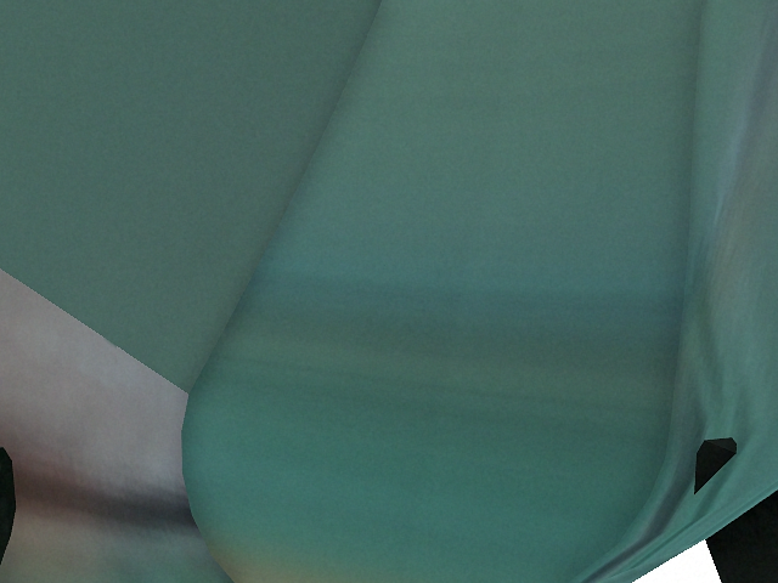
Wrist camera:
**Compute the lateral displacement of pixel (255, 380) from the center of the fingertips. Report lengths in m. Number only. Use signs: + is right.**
-0.029

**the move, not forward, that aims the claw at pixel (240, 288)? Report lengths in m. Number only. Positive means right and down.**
[-0.036, -0.023]

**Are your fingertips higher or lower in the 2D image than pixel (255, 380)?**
lower

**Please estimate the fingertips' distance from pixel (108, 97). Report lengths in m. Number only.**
0.098

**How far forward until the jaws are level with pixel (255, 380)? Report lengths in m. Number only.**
0.081

